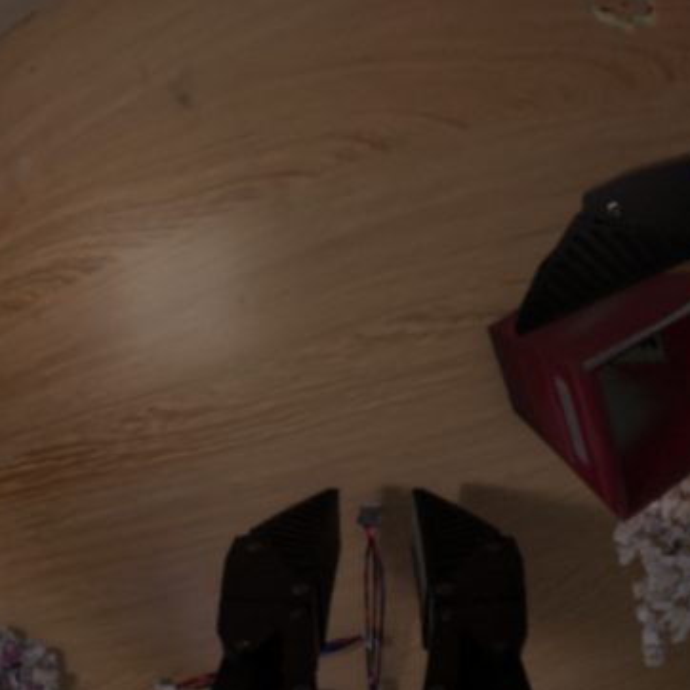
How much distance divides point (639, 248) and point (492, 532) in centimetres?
9.7

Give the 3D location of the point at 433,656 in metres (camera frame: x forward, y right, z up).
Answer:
(0.092, 0.018, -0.065)

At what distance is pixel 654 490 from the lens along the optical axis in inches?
3.98

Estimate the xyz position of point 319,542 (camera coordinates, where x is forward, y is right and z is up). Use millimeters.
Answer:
(147, -8, -60)

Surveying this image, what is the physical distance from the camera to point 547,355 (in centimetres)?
12.6

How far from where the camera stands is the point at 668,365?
5.29 inches

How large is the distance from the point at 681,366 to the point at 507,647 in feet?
0.306

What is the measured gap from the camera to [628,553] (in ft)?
0.669

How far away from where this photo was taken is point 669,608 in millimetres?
202

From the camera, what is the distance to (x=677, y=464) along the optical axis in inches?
4.06

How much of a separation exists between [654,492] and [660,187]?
7.9cm

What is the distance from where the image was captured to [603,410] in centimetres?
9.9

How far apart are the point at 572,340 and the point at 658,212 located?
44 mm

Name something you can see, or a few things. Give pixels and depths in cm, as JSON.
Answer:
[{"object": "red carton", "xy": [675, 393], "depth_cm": 13.1}]

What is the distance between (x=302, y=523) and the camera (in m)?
0.160
